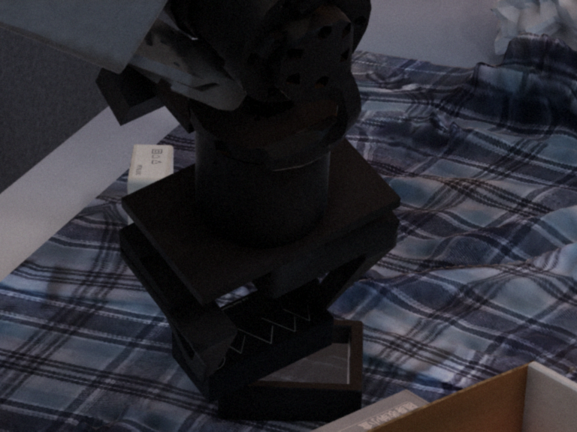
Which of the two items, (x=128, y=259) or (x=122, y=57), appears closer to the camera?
(x=122, y=57)

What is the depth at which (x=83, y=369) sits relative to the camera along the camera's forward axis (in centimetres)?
109.4

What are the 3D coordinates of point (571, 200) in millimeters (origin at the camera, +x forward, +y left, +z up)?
(1286, -169, 9)

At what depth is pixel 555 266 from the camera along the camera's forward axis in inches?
46.96

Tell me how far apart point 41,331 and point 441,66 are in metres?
0.45

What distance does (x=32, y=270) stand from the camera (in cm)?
119.0

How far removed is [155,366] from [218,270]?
20.3cm

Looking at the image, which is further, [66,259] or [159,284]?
[66,259]

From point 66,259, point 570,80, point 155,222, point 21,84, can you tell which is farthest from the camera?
point 21,84

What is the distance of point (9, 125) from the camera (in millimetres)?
2517

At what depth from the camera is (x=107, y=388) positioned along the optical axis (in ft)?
3.54

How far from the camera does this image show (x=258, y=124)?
0.87m

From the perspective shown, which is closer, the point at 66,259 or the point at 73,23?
the point at 73,23

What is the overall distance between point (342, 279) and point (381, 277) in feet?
0.68

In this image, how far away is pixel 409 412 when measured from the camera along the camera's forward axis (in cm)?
98.3

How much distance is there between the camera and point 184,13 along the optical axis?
0.84 meters

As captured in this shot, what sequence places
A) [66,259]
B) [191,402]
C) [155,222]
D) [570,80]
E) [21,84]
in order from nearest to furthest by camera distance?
[155,222] < [191,402] < [66,259] < [570,80] < [21,84]

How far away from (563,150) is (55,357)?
391 millimetres

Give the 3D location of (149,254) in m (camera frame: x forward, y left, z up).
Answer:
(0.936, 0.060, -0.017)

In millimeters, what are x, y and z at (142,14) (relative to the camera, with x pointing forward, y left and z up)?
(800, 54, 75)

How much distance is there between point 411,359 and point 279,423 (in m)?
0.09

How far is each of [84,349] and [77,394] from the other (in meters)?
0.04

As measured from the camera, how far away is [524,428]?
1039mm
